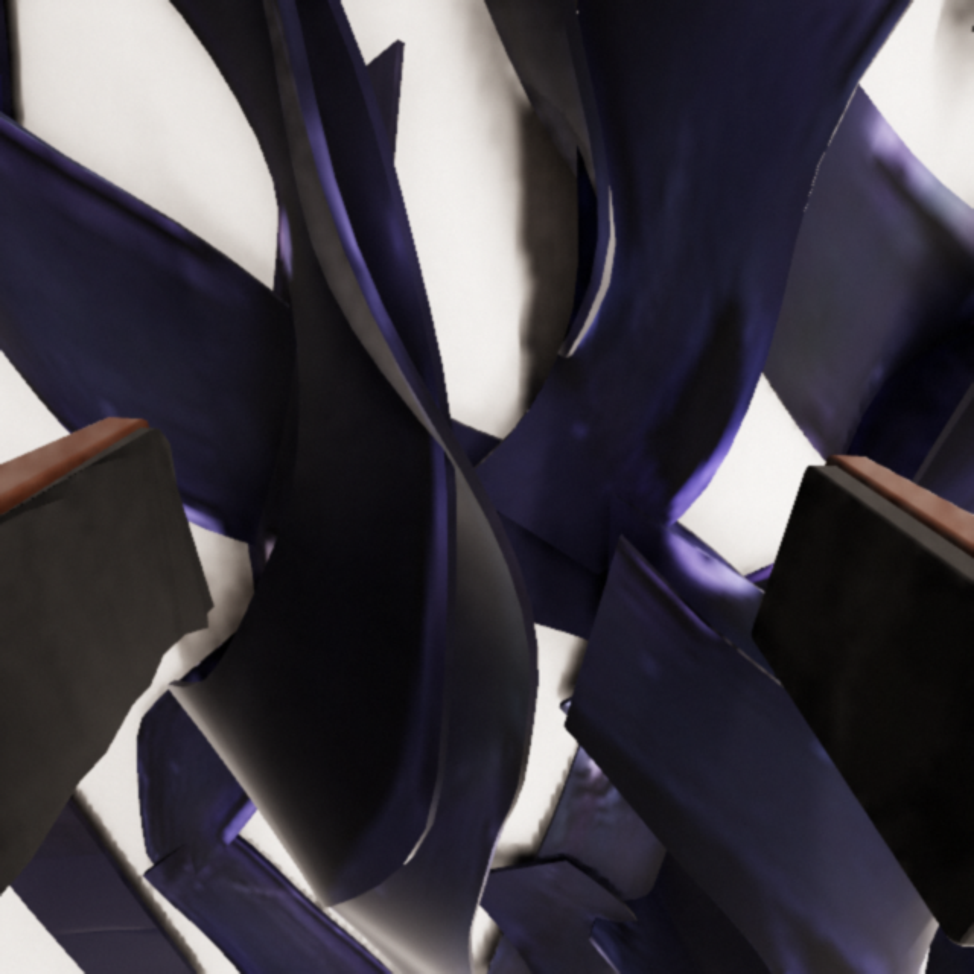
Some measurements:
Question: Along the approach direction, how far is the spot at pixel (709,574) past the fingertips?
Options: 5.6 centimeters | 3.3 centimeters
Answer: 3.3 centimeters

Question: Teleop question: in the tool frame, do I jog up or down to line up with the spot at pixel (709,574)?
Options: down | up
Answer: down

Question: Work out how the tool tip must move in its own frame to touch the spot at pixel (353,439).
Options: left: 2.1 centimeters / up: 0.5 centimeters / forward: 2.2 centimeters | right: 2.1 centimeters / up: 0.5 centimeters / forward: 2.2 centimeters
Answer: left: 2.1 centimeters / up: 0.5 centimeters / forward: 2.2 centimeters

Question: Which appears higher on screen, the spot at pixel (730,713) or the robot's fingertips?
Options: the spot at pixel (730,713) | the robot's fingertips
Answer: the robot's fingertips

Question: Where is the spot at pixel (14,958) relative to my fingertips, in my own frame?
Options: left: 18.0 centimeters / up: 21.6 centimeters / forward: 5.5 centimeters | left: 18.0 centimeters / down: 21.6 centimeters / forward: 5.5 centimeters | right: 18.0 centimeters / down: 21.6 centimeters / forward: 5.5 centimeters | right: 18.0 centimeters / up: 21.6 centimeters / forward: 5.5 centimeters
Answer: left: 18.0 centimeters / down: 21.6 centimeters / forward: 5.5 centimeters

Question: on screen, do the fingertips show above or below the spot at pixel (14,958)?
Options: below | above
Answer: above

